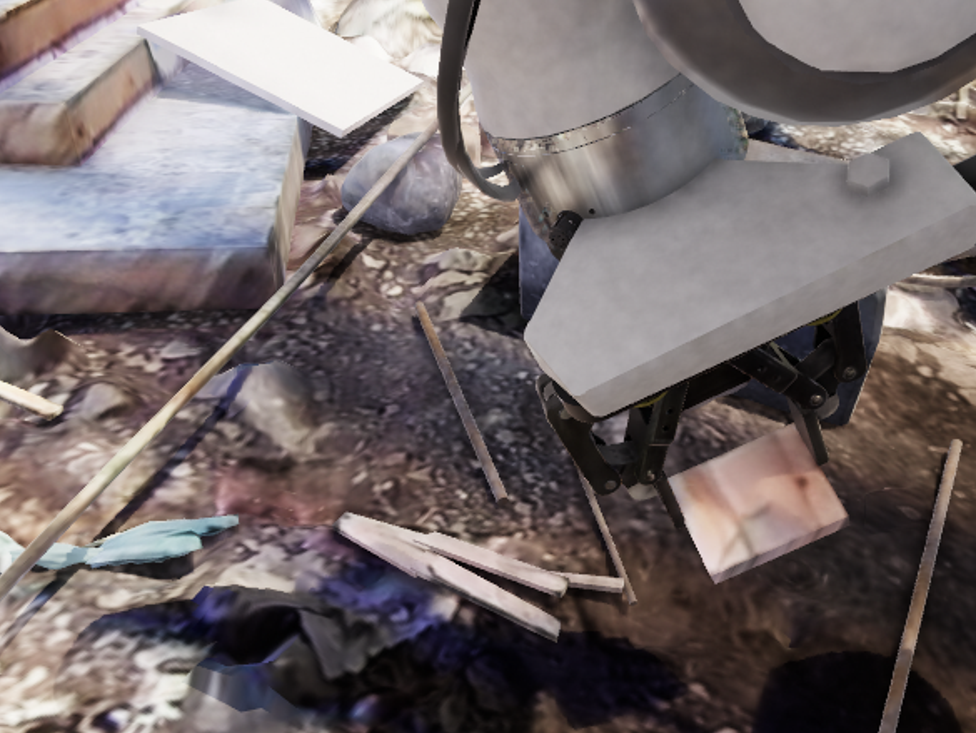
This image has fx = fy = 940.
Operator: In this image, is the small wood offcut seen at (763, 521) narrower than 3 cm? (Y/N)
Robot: N
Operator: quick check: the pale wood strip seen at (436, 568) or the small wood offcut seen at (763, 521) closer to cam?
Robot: the small wood offcut
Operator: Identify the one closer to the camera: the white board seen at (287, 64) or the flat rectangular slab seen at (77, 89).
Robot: the flat rectangular slab
